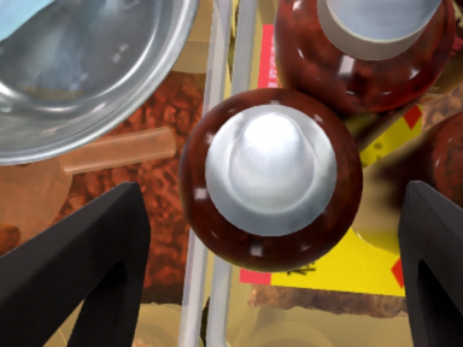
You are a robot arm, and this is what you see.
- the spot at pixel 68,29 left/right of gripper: Left.
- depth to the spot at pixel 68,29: 27cm.
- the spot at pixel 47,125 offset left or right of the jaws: 13cm left.
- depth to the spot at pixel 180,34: 21cm.
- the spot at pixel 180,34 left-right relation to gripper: Left.
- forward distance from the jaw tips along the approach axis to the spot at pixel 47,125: 14cm.
